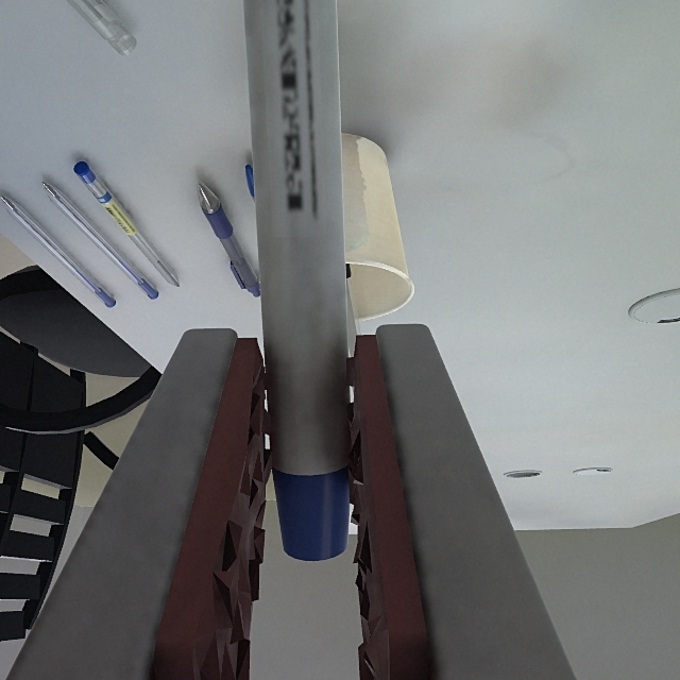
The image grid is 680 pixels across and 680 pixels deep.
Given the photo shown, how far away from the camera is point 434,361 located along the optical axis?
0.210 ft

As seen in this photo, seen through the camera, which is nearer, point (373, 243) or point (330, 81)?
point (330, 81)

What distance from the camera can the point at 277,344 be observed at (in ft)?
0.231

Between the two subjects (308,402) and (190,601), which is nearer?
(190,601)

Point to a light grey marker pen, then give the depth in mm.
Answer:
(298, 329), 69 mm

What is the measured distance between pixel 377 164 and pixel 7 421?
850mm

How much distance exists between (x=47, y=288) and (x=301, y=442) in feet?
3.742

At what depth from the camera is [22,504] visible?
1.277 meters

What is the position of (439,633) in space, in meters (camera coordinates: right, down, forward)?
(0.005, 0.015, 0.036)

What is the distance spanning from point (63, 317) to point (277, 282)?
1201 mm

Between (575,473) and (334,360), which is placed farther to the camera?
(575,473)

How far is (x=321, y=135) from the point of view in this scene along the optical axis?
0.217 ft

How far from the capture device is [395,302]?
0.348m

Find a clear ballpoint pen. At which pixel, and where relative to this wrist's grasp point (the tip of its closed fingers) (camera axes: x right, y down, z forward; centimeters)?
(65, 257), offset (-16.2, -5.6, 35.4)

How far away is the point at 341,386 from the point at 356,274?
11.64 inches

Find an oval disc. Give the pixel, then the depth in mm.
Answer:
(655, 311), 543 mm

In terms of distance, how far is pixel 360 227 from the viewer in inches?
12.16

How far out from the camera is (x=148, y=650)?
3.6 centimetres

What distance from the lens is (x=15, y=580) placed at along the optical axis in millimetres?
1301

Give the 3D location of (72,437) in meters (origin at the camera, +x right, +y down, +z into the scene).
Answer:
(-0.547, 0.199, 1.464)
